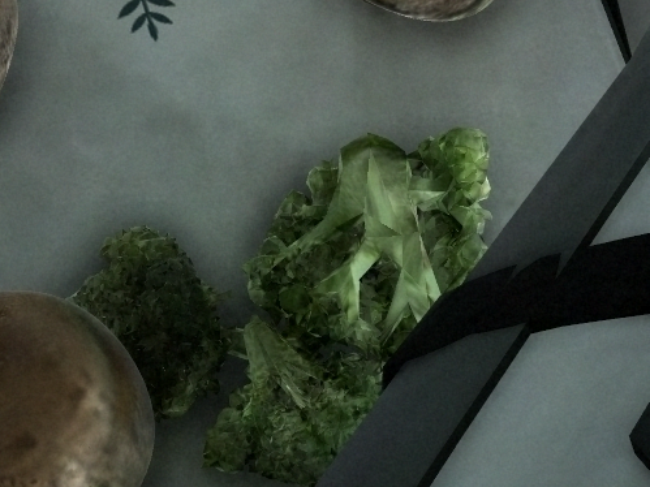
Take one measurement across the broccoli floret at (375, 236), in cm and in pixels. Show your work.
Real size ~ 6.1 cm
Opposite edges: (289, 331), (475, 129)
Size in pixels = sqrt((475 - 289)**2 + (331 - 129)**2) = 275 px
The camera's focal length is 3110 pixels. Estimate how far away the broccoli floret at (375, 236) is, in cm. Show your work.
Depth = focal length * real size / size in pixels = 3110 * 6.1 / 275 = 69.0 cm
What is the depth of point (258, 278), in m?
0.691
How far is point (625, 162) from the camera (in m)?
0.285
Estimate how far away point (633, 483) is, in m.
0.239
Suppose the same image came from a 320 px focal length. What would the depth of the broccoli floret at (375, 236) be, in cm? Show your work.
Depth = focal length * real size / size in pixels = 320 * 6.1 / 275 = 7.1 cm
